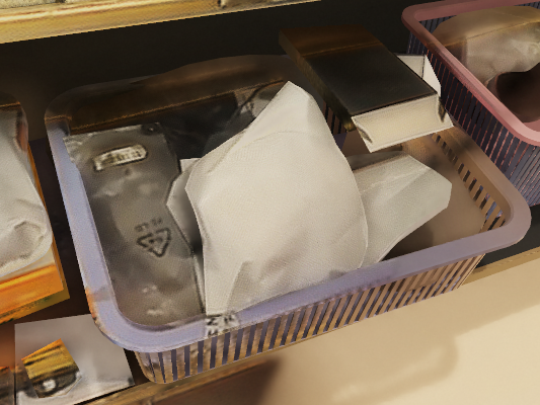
- Measure the lilac plastic basket seen at (157, 359) to the white bag seen at (278, 235), straight line. Measure in cm.
- Roughly 14.1 centimetres.
- Measure the surface at (239, 129) to the surface at (6, 221), straight line. Measure in cm.
- Roughly 22.8 centimetres.
- The white bag seen at (278, 235) — depth? Measure in cm.
- Roughly 42.6 centimetres.
- Looking at this photo, what's the depth of the lilac plastic basket seen at (157, 359)? Measure in cm.
- Roughly 46.3 centimetres.
- Give the depth of the surface at (239, 129) relative to the camera. Measure in cm.
- Roughly 59.1 centimetres.
- The surface at (6, 221) — depth? Measure in cm.
- Roughly 48.8 centimetres.
